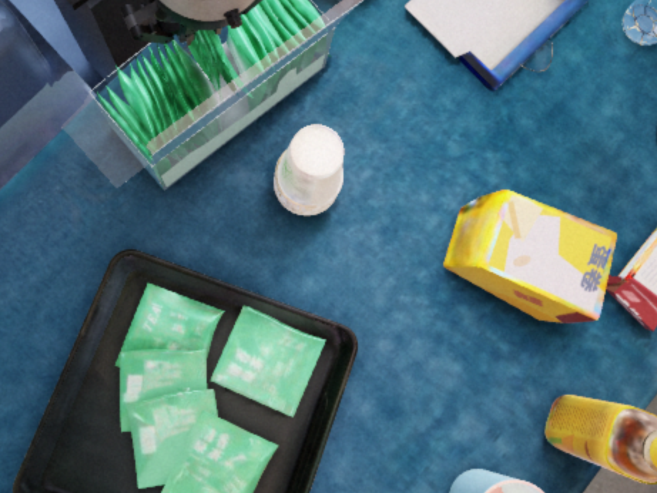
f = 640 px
need distance the green tea sachet at (171,375) to the yellow snack package at (525,272)
Report lengths in m.

The distance is about 0.380 metres.

Can you tell if the yellow drink bottle at (633,432) is more than 0.7 metres away from the camera?

no

Depth to the yellow snack package at (525,272), please. Report lengths in m.

Roughly 0.672 metres.

Please report the distance between the lens and the spot at pixel (180,221). Report lengths in m.

About 0.707 metres from the camera.

distance from camera to the green tea sachet at (171,375), in m?

Around 0.661 metres.

i need the depth for the spot at pixel (643,133)
Report lengths in m.

It's about 0.791 metres away.

The spot at pixel (575,53) or the spot at pixel (298,368): which one is nearer the camera?

The spot at pixel (298,368), I think.

is the spot at pixel (198,227) closer than 0.95 metres to the camera

yes

